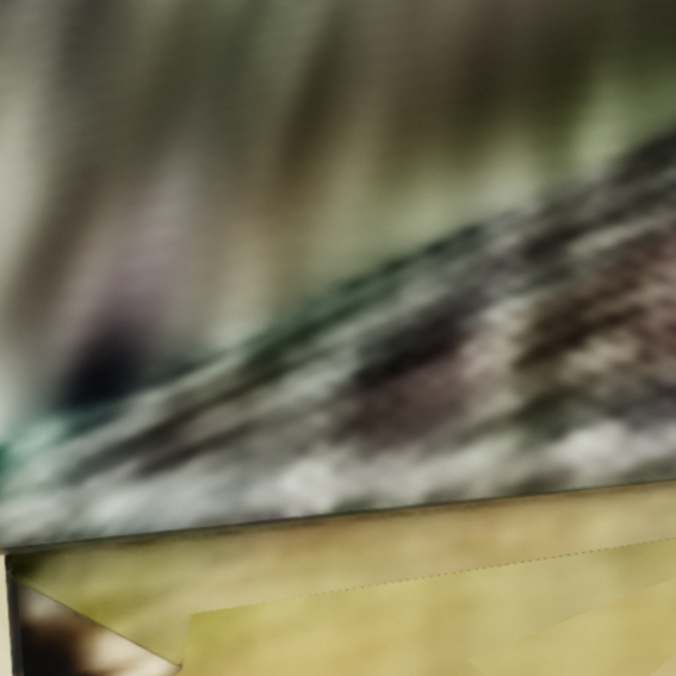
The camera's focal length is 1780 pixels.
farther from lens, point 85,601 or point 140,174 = Point 140,174
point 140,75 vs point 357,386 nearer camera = Point 357,386
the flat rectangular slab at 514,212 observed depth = 21 inches
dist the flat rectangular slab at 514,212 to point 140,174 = 5 inches
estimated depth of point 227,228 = 21 inches
